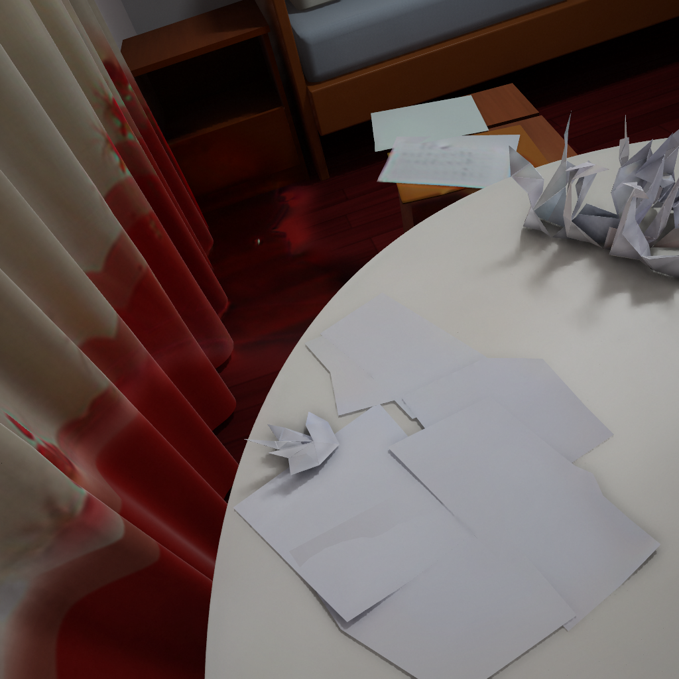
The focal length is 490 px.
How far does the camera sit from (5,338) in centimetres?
54.5

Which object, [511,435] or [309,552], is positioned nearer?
[309,552]

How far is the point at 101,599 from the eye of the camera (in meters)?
0.57

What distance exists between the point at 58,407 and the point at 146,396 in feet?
0.86

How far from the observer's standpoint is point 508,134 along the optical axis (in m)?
1.13

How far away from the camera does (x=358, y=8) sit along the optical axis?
1690 millimetres

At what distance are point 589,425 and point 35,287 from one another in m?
0.69

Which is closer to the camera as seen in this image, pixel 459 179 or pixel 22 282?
pixel 22 282

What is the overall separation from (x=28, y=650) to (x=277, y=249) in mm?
1481

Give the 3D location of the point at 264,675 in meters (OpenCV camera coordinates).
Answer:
(-0.042, 0.188, 0.274)

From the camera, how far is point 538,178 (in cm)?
41.7

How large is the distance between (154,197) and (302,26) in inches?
36.03

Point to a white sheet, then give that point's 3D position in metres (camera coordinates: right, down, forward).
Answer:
(451, 110), at (0.289, -0.589, 1.257)

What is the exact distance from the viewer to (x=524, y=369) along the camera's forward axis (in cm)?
36.6

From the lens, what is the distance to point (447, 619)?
0.27m

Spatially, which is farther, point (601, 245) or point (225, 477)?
point (225, 477)

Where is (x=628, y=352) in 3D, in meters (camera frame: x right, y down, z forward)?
(0.212, 0.009, 0.358)

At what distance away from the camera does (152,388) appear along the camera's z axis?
35.04 inches
